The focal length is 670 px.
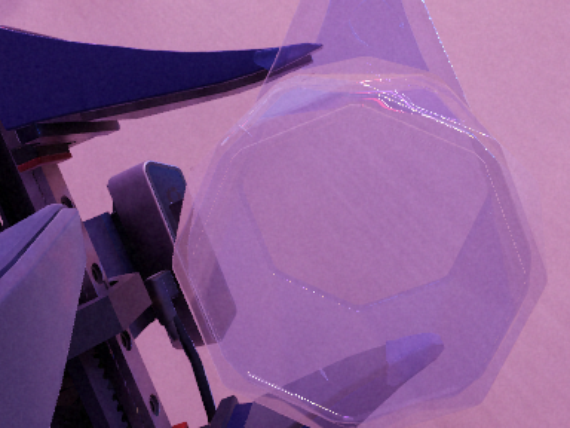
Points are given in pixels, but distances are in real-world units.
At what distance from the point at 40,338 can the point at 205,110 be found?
14.91 inches

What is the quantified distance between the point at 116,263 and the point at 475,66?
0.21 metres

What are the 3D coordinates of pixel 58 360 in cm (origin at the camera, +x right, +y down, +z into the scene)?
(-2.4, 1.5, 7.0)

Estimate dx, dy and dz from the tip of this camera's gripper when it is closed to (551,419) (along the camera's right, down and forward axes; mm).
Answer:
(83, 73, 170)

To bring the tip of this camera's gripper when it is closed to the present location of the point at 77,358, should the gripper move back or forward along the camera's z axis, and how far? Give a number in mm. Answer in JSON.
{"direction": "forward", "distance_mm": 85}

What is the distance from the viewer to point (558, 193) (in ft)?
0.96

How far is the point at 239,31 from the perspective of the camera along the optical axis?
45.6 centimetres

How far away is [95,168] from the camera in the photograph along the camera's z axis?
462 millimetres

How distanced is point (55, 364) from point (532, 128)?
28.7 cm

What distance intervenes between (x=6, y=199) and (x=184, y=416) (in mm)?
185

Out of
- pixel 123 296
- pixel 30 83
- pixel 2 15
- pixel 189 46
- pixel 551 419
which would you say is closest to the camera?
pixel 30 83

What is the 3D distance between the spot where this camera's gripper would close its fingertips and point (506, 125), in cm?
25.9

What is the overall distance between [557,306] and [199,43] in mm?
306

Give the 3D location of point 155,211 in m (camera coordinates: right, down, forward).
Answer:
(-0.049, -0.001, 0.250)

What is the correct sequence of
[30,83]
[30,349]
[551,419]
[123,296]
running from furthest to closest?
[551,419] > [123,296] > [30,83] > [30,349]

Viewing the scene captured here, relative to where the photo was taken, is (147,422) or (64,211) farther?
(147,422)

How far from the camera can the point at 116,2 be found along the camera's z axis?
0.56m

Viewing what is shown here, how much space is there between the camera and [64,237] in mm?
72

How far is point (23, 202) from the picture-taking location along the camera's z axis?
180 millimetres

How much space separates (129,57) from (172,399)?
0.749 ft

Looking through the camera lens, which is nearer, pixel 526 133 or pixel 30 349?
pixel 30 349

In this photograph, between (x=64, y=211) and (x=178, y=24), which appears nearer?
(x=64, y=211)

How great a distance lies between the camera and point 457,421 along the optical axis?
0.27 meters

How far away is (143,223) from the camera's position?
0.838 ft

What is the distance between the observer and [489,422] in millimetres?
263

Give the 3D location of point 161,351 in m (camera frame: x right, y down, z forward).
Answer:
(-0.066, 0.074, 0.357)

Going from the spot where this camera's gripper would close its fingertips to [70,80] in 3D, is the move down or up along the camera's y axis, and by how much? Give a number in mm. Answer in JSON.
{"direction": "up", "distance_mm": 34}
